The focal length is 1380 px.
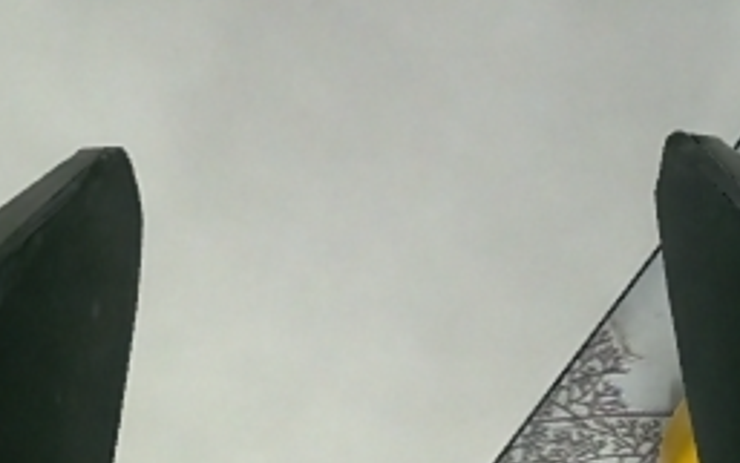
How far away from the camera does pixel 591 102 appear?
253 mm

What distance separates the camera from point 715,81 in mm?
250

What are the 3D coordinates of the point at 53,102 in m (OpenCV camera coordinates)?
(-0.059, -0.024, 0.260)

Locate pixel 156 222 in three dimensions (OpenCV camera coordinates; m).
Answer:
(-0.042, -0.002, 0.273)

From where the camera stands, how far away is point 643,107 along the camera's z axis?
254mm

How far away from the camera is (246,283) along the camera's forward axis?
0.28 meters

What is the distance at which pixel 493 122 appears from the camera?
25.7 centimetres

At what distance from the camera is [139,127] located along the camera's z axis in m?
0.26

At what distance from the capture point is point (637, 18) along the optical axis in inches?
9.62

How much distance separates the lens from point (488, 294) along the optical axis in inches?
10.90

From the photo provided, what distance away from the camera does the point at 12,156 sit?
0.27 metres

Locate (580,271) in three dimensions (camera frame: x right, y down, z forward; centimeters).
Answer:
(4.2, 0.8, 27.3)
